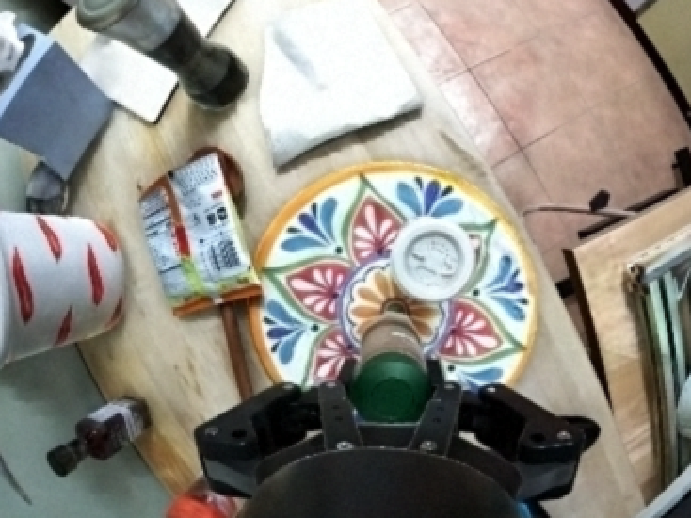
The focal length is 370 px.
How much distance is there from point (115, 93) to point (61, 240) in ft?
0.63

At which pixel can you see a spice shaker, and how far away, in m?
(401,334), 0.225 m

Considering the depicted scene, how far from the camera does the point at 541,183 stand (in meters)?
1.16

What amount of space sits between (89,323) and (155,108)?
0.772 ft

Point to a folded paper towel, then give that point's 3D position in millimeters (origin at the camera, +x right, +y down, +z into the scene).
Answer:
(362, 87), at (12, -156, 311)

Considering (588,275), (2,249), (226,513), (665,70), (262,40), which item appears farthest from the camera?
(665,70)

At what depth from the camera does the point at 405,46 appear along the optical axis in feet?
1.03

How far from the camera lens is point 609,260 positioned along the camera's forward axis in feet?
1.16

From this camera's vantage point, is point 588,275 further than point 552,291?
Yes

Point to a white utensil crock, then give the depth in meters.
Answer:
(70,292), 0.278 meters

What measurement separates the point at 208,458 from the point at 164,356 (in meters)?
0.30

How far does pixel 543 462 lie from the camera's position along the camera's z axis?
0.316 ft

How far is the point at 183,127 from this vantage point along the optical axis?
1.145 ft

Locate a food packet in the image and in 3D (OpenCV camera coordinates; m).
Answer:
(183, 228), at (-0.152, -0.025, 0.321)

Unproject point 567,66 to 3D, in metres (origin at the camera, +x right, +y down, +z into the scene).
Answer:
(0.854, -0.750, 1.104)

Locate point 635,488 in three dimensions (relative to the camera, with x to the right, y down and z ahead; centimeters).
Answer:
(35.9, 31.8, 30.6)

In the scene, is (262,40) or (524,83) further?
(524,83)

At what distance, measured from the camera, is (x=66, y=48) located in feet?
1.22

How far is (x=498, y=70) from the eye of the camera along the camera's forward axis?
114.7 cm

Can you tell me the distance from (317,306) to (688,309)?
470 millimetres

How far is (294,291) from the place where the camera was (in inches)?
13.05

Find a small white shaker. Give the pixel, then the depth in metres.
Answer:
(437, 266), 0.207 metres

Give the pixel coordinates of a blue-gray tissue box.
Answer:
(63, 97)
